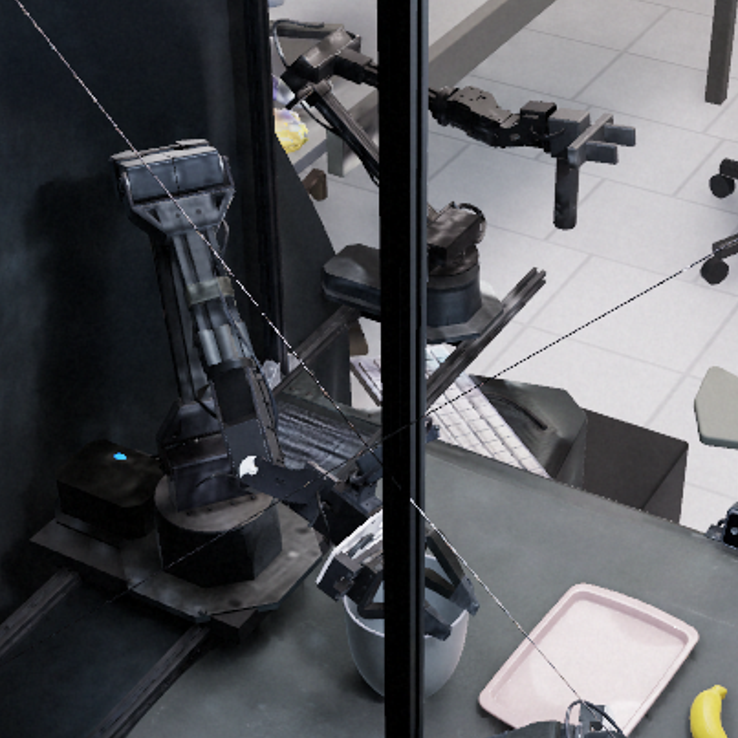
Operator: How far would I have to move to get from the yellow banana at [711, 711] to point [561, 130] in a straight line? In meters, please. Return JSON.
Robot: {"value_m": 0.69}
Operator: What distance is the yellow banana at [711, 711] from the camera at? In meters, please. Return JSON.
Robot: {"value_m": 1.75}
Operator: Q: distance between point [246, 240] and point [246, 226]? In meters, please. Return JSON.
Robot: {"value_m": 0.02}
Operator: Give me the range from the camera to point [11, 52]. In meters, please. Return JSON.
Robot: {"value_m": 1.80}
